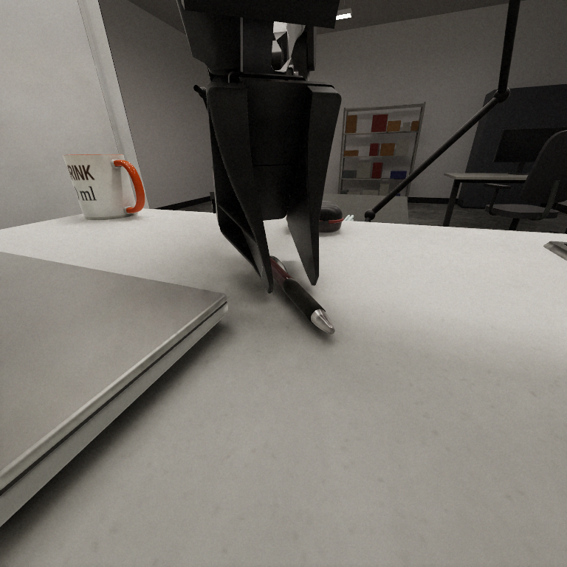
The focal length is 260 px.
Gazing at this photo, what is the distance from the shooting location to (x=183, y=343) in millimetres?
118

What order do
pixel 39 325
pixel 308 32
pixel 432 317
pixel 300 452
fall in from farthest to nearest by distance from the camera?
pixel 308 32 > pixel 432 317 > pixel 39 325 > pixel 300 452

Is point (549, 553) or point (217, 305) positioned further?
point (217, 305)

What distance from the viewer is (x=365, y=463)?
0.084 meters

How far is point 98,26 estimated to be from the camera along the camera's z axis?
1.761 ft

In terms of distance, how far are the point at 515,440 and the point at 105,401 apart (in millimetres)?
140

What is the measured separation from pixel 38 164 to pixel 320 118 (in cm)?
56.8

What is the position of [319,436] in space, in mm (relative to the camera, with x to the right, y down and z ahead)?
(13, 54, 92)

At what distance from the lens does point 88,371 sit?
9.4cm

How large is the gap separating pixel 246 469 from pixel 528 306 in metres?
0.196

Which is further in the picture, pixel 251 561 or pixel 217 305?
pixel 217 305

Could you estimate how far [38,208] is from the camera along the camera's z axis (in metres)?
0.478

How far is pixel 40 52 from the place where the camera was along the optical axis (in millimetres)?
451

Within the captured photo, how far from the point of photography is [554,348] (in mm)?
132

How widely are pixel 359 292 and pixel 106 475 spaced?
0.536 ft

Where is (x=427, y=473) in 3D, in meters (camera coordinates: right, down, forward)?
(0.045, 0.059, 0.081)

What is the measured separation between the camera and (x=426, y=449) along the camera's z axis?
8.8 cm

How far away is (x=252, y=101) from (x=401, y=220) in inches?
37.51

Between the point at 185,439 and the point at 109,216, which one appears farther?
the point at 109,216

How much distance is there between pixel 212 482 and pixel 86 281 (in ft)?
0.483

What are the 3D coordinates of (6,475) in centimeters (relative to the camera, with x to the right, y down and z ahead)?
(-6.8, 4.7, 6.4)

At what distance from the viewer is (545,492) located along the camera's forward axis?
0.076 m

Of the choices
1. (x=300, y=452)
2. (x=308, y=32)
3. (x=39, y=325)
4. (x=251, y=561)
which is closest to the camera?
(x=251, y=561)
